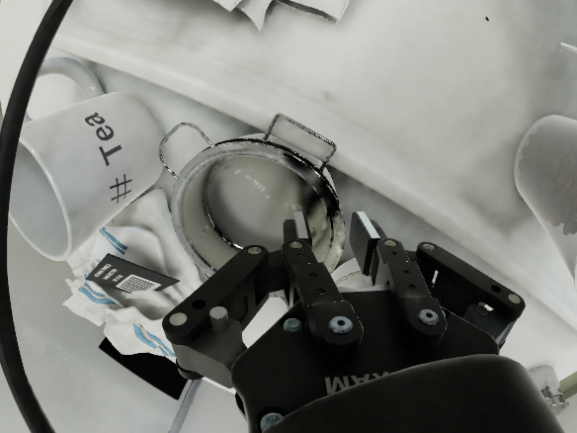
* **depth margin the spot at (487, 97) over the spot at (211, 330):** 1.6 inches
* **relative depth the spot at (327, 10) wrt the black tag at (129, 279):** -3.6 inches
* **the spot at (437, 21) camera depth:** 4.4 inches
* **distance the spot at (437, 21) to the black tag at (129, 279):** 10.7 inches
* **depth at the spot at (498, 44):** 4.2 inches
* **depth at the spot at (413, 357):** 2.7 inches
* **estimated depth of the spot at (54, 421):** 11.5 inches
